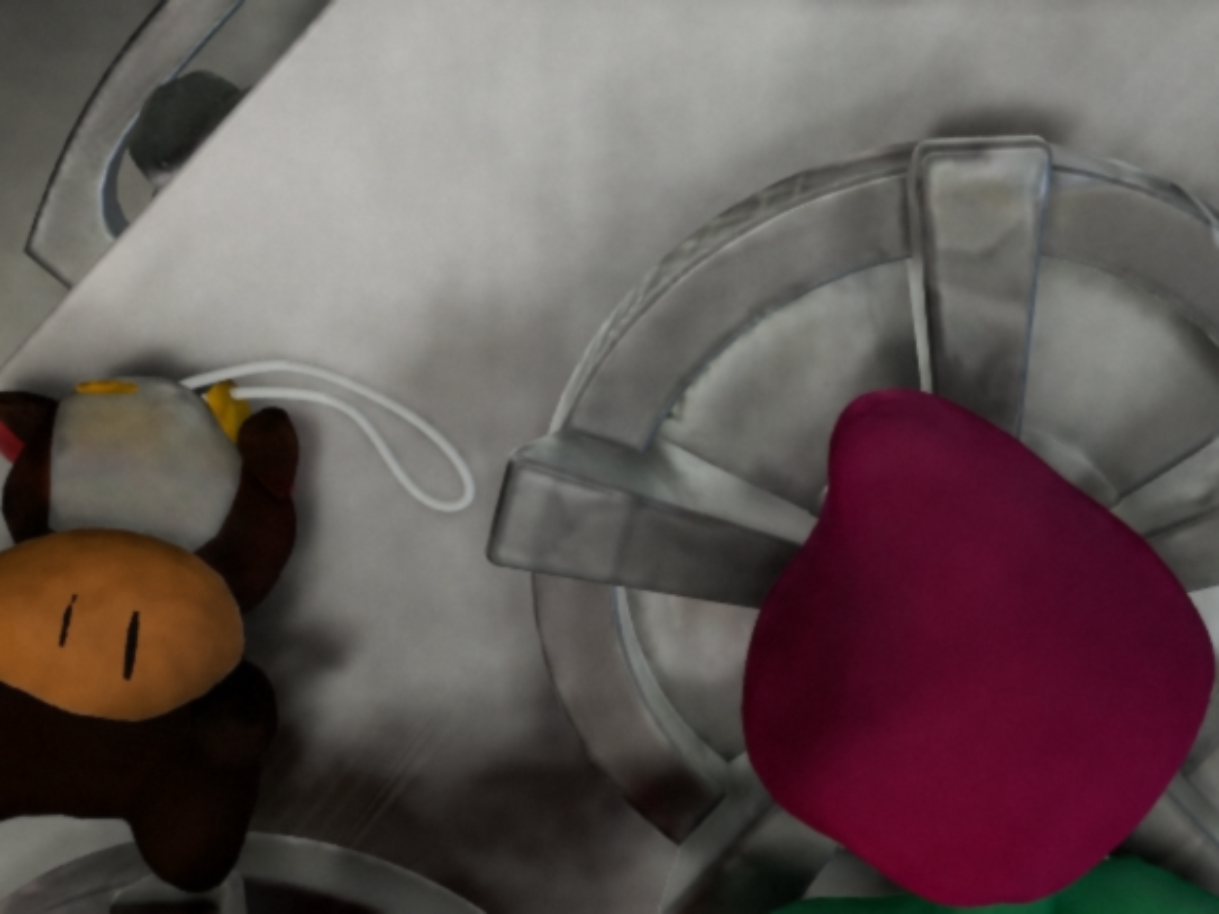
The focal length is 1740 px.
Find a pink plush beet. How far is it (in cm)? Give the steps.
Location: (976, 703)
Edge pixels: (745, 649), (1216, 649)
Apparent size = 1216 - 745 = 471 px
Physical size: about 6.2 cm
Depth = focal length * physical size / apparent size = 1740 * 6.2 / 471 = 22.9 cm
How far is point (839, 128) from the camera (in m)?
0.25
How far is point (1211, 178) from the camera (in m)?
0.25
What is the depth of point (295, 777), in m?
0.29
